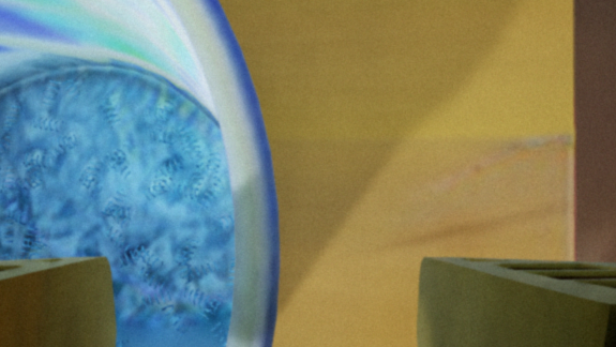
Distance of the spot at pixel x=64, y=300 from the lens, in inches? Close to 3.0 in.
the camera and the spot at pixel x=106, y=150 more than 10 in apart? No
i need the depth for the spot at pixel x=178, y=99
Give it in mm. Roughly 212 mm from the viewpoint.
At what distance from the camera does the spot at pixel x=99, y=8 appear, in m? 0.174 m, roughly.
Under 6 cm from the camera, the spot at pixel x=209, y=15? No
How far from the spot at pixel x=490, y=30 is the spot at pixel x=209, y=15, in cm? approx 13.2 cm
